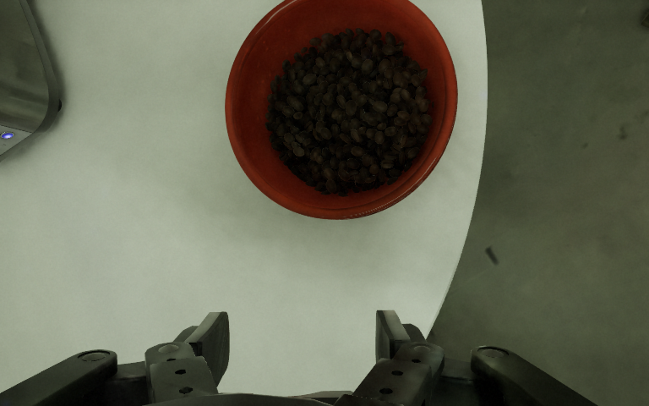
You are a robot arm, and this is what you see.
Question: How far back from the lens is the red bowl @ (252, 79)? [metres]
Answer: 0.359 m.

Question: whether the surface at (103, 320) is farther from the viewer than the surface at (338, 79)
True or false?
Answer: True.

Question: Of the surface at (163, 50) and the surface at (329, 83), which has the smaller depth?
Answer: The surface at (329, 83).

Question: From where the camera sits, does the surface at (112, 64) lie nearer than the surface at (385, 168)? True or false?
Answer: False.

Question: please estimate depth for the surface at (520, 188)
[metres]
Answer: 1.053 m.

